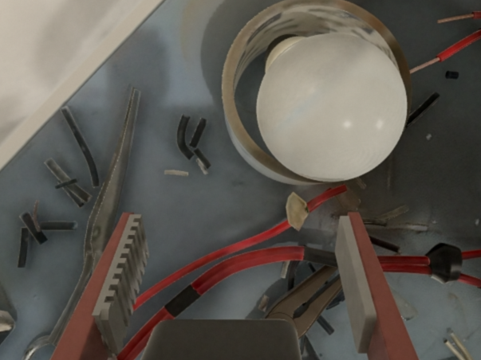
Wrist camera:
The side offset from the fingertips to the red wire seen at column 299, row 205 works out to 2.8cm to the right.
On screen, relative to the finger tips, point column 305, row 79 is higher.
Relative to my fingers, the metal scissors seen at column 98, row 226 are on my left.
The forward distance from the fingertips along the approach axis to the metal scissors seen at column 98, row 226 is 4.7cm.
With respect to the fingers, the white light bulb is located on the right.
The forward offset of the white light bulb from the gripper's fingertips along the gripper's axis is 1.4cm.
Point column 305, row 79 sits 6.0cm from the gripper's fingertips.
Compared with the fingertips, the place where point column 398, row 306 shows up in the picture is lower.
